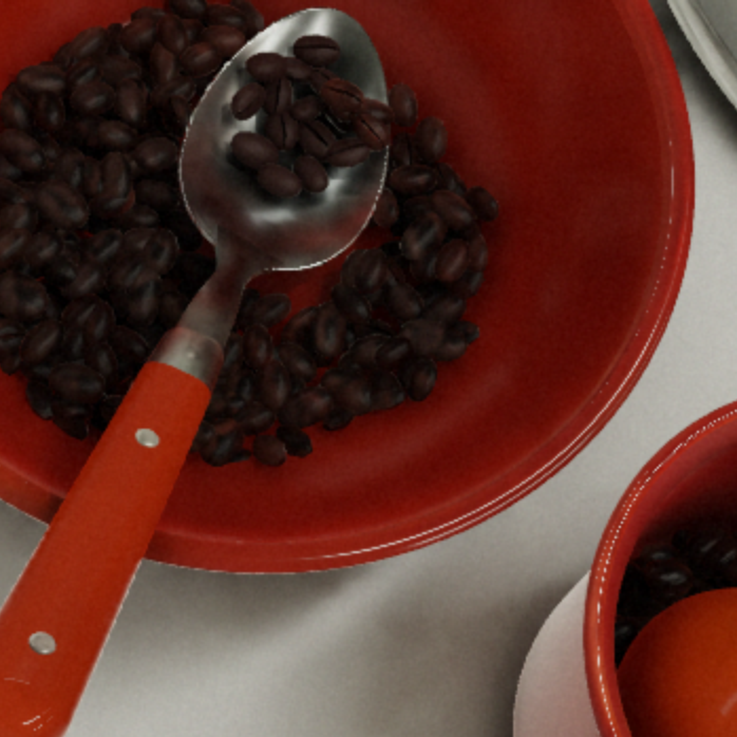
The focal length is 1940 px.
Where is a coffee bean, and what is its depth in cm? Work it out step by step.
Pixel: (300, 406)
Endpoints: (287, 405), (354, 411)
Apparent size = √((354 - 287)² + (411 - 405)²) = 67 px
Real size ≈ 1.3 cm
Distance from the camera = focal length × real size / apparent size = 1940 × 1.3 / 67 = 37.6 cm
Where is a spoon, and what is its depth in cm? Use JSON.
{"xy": [3, 687], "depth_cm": 27.7}
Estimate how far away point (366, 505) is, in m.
0.360
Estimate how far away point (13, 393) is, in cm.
37.0
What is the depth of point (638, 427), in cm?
40.2
